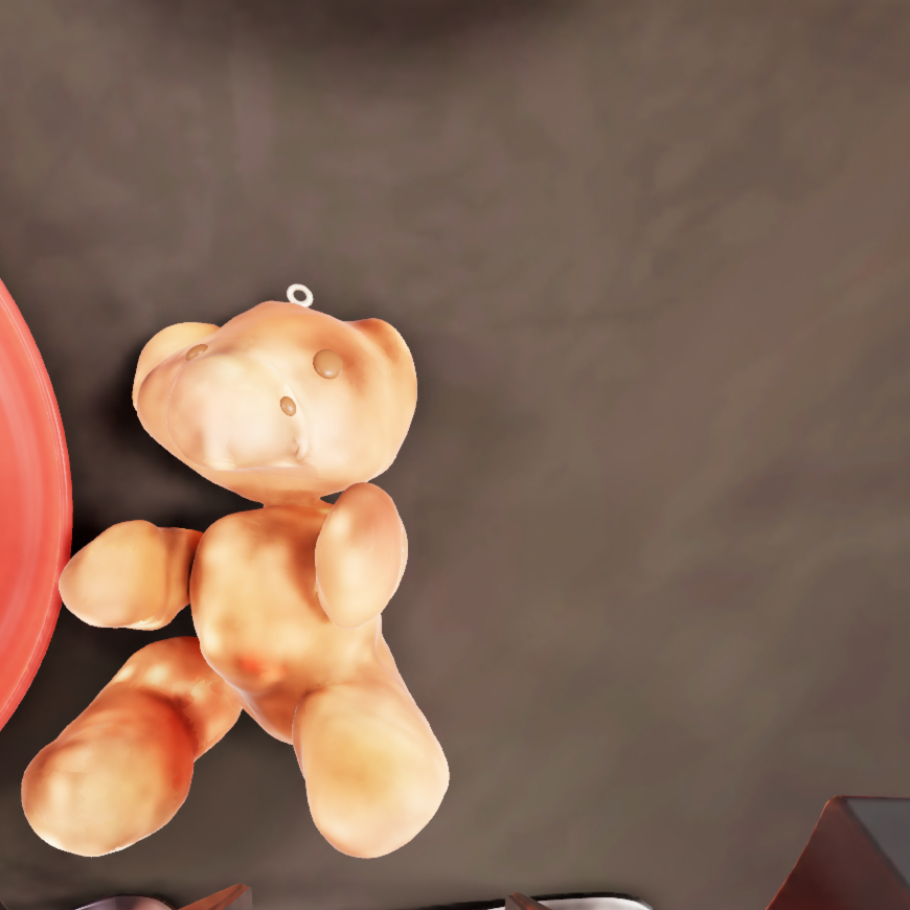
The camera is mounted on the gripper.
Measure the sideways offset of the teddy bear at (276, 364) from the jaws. 2 cm to the left
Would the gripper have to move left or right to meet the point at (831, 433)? right
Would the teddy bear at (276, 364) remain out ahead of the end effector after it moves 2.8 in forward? nope
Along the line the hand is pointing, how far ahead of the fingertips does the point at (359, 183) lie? 11 cm
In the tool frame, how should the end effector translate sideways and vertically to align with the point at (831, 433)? 11 cm to the right / 6 cm up
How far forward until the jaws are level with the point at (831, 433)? 9 cm
